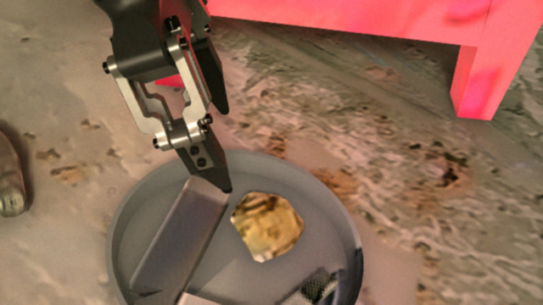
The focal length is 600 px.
What's the range from the camera to point (193, 242) in centimeters? Format: JSON -> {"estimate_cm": 41.2}
What's the range from the camera to the yellow scrap at (254, 220) in centimeters? Format: JSON -> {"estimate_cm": 43.9}
What's the range from the camera to point (129, 207) in centimeters? Format: JSON -> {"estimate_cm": 42.9}
What's the range from the camera to point (239, 161) in centimeters? Format: JSON -> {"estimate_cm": 47.4}
